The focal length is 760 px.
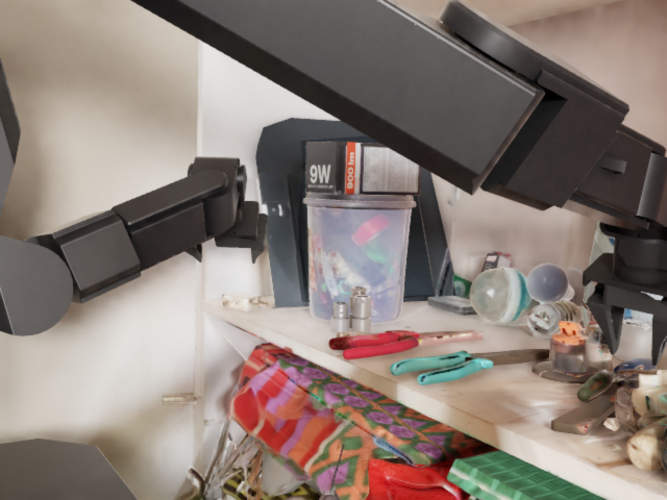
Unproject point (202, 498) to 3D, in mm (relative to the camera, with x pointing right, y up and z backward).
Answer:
(-218, -415, -1278)

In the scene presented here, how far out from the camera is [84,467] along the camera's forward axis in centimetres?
92.6

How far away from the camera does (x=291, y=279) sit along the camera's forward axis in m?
1.259

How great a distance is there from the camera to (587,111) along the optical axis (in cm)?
54.5

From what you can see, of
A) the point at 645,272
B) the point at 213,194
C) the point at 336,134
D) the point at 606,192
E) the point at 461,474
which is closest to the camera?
the point at 606,192

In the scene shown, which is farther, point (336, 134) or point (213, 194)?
point (336, 134)

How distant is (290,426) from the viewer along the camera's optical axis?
3.778ft

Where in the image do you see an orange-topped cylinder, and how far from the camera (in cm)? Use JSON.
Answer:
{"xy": [571, 340], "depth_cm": 83.3}

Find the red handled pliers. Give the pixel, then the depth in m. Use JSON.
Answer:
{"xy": [355, 348], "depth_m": 0.905}

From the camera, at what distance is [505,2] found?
109.7 centimetres

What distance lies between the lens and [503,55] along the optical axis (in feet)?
1.599

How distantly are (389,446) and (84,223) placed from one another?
1.592 feet

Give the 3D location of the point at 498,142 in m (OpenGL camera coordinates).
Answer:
(0.109, 0.071, -0.505)

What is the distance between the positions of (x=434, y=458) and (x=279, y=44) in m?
0.675

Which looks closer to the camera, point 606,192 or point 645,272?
point 606,192

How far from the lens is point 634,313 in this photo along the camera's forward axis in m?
0.977

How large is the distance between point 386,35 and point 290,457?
77.2 cm

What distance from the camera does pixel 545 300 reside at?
3.587ft

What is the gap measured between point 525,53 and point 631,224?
10.44 inches
